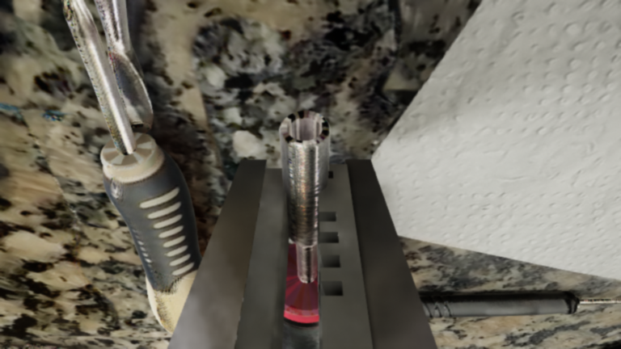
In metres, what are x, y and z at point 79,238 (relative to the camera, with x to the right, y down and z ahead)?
(-0.053, 0.015, 0.115)

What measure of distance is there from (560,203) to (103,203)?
95 mm

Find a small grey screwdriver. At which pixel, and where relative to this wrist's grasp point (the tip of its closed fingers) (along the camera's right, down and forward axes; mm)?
(447, 308), offset (37, 32, 61)

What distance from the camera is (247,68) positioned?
7.8cm

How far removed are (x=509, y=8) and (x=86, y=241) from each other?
10.0cm

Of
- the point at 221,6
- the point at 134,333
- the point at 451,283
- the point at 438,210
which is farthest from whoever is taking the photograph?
the point at 134,333

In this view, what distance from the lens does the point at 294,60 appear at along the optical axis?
3.04 inches

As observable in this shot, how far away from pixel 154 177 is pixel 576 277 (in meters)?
0.109

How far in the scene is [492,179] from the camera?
0.097 meters

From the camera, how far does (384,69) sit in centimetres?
7.9

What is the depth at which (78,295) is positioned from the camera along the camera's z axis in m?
0.137

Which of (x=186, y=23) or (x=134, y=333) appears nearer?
(x=186, y=23)

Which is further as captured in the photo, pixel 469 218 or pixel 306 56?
pixel 469 218

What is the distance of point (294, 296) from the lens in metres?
0.081

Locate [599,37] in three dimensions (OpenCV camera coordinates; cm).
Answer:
(4.2, -2.0, 7.2)

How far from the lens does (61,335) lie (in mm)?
158

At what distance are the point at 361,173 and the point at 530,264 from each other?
3.13 inches

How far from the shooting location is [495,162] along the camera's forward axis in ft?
0.306
